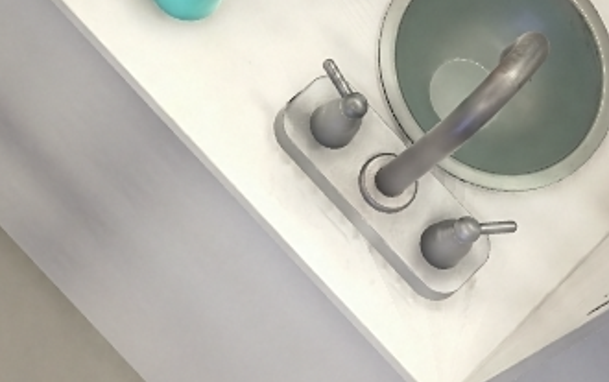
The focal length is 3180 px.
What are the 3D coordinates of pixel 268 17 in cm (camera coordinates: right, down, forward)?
(-2.3, -10.9, 200.2)

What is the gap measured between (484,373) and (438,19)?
270 millimetres

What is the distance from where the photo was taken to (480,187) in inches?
79.36

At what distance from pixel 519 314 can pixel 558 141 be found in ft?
0.44

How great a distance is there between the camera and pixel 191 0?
6.419ft

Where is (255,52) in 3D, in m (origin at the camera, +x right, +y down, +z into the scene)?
(-0.031, -0.087, 1.993)

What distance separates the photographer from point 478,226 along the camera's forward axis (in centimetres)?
193.8

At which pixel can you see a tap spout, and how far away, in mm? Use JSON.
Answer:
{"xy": [451, 131], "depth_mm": 1869}

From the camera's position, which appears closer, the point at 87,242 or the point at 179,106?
the point at 179,106

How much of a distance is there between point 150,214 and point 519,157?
0.811 ft

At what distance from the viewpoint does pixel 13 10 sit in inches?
80.44

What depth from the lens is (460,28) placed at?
2.10 meters

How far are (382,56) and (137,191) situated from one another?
0.20 m

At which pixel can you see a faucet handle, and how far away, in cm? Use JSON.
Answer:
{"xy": [336, 113], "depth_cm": 194.6}

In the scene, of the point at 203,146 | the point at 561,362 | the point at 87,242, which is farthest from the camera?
the point at 87,242

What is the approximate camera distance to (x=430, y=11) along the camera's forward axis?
6.829 feet

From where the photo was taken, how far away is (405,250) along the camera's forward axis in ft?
6.47

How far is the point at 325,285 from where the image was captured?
196.8 cm

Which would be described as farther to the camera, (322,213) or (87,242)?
(87,242)
